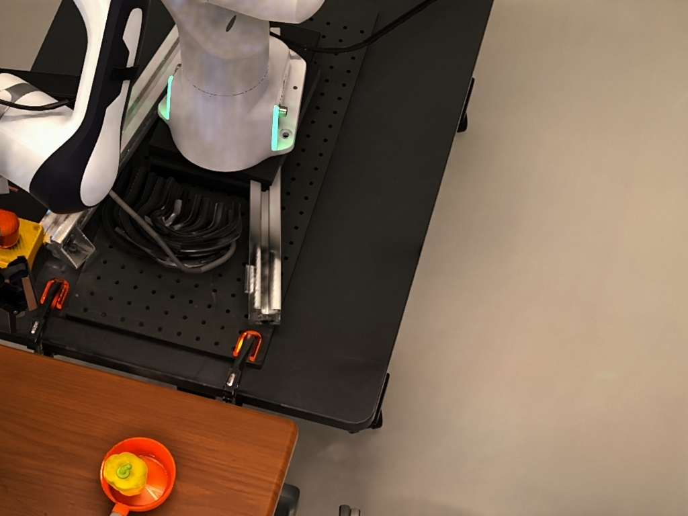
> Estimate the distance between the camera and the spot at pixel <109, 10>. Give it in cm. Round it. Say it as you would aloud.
One hundred eighty-three centimetres
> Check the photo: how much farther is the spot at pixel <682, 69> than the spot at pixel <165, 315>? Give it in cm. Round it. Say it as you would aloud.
One hundred centimetres
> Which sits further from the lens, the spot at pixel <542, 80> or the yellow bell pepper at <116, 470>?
The spot at pixel <542, 80>
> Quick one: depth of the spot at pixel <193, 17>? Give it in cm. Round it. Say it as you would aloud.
Two hundred twenty-two centimetres
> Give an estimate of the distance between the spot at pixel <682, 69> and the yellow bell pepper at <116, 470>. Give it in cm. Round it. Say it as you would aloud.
One hundred sixty-one centimetres
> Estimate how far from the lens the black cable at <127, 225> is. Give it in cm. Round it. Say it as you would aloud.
Two hundred thirty-nine centimetres
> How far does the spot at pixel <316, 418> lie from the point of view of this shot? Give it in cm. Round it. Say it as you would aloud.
Two hundred thirty-three centimetres
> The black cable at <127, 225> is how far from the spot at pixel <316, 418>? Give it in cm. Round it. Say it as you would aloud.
Thirty-five centimetres
